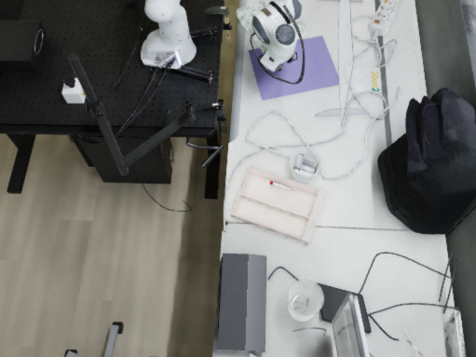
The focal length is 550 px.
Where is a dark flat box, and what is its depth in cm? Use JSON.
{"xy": [247, 335], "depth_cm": 169.2}
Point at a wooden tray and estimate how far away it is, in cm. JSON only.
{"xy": [249, 207], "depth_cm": 195.2}
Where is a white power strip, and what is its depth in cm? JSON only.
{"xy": [381, 28], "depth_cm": 225.7}
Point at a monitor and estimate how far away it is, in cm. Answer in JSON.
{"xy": [349, 312], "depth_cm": 135.3}
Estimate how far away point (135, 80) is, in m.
2.189
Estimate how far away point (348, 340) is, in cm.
140.7
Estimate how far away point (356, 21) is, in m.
2.335
